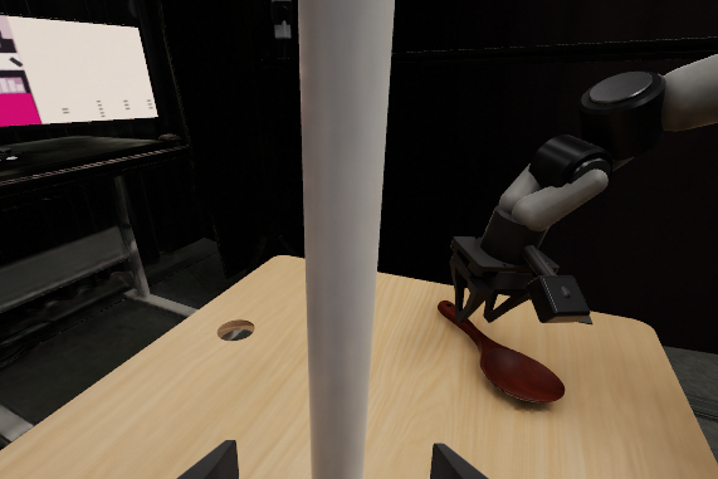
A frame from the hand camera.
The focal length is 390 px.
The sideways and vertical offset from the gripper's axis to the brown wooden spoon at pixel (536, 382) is 22.1 centimeters to the right and 15.3 centimeters down.
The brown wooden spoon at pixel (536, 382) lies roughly 39.2 centimeters from the fingertips.
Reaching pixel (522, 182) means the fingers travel 19.8 centimeters to the right, 5.5 centimeters up and 33.6 centimeters forward.
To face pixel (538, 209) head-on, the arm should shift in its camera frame up.
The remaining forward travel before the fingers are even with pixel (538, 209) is 30.1 centimeters.
